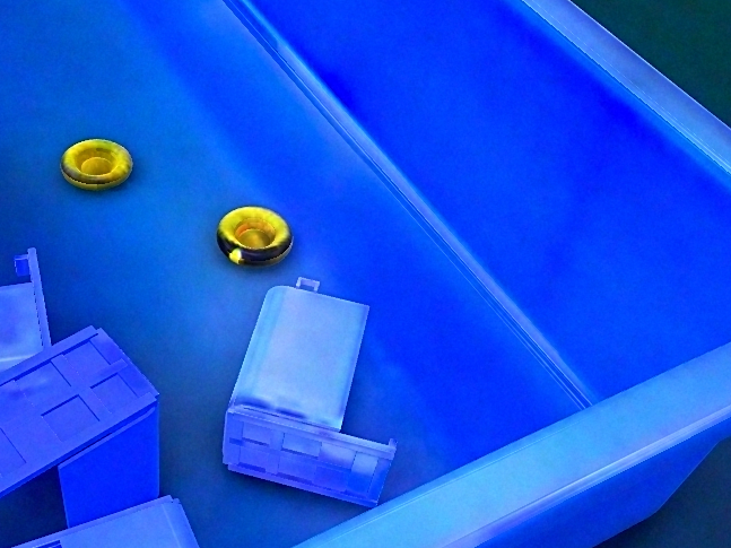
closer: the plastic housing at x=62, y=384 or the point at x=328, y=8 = plastic housing at x=62, y=384
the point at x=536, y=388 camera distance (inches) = 10
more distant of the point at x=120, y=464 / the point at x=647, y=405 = point at x=120, y=464
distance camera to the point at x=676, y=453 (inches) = 6
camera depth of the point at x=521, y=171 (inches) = 10
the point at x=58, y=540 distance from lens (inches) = 7
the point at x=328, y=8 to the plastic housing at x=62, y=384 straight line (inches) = 7
